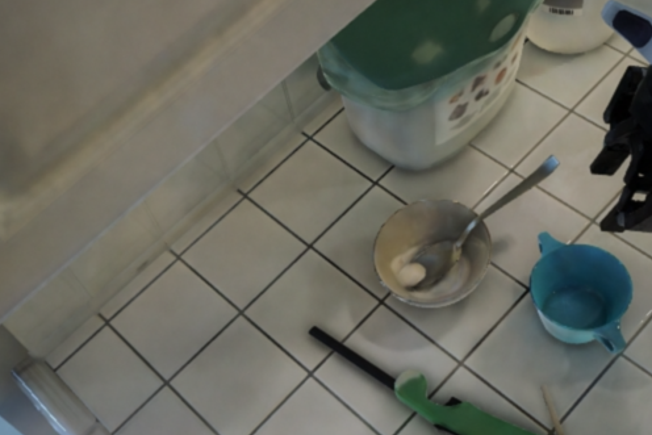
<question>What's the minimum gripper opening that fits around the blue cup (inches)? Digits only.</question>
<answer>3.8</answer>
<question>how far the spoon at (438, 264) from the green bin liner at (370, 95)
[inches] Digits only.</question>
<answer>8.0</answer>
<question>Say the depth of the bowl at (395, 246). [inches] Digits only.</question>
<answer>39.1</answer>
